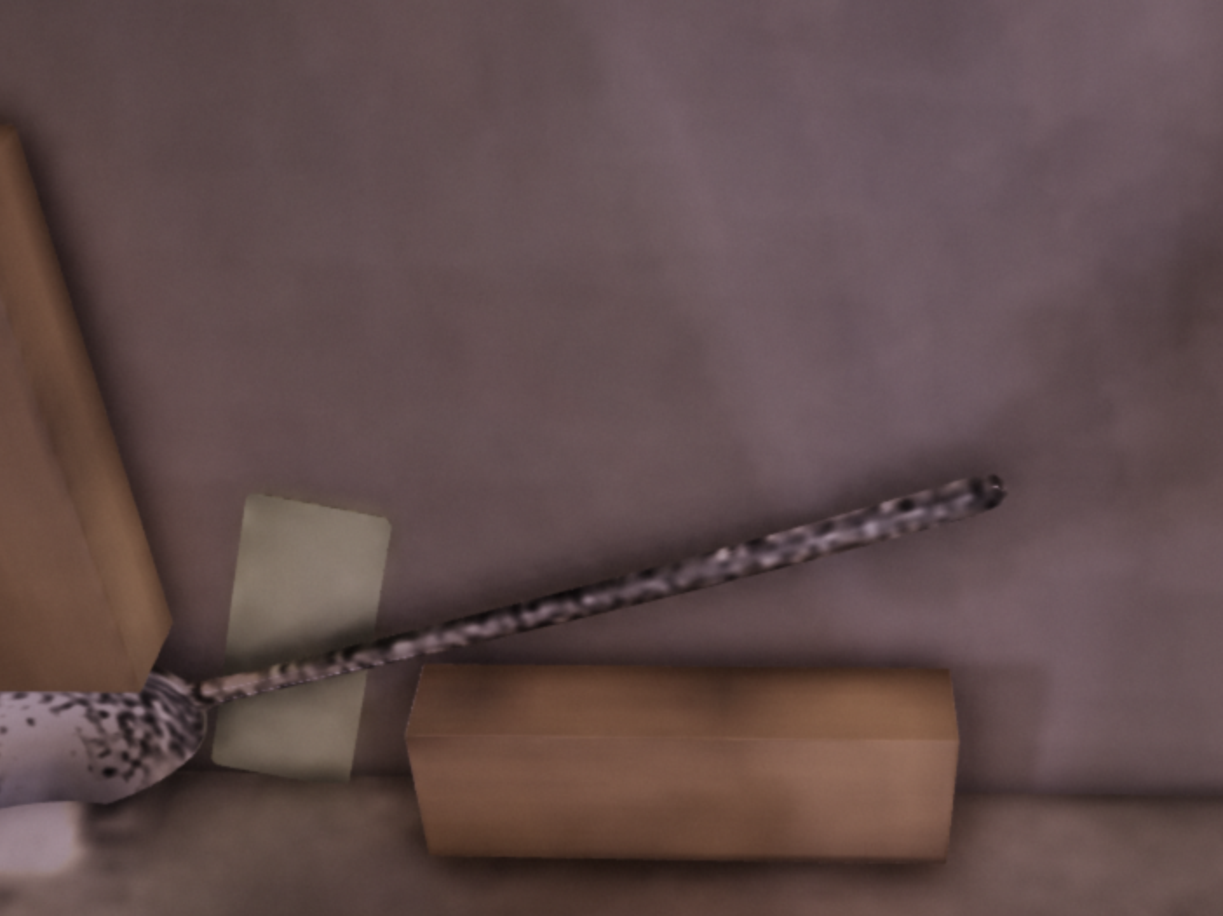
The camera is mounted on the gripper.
Q1. length the light brown block at (568, 782) please
No need to be exact. Spell it out.
A1. Three inches

Q2. What's the minimum gripper opening that fits around the light brown block at (568, 782)? No need to be exact. Spell it out.
A2. One inch

Q3. Give the 3D distance separating the spoon at (115, 737) and the light brown block at (568, 782). No need to be exact. Spell it out.
A3. Three inches

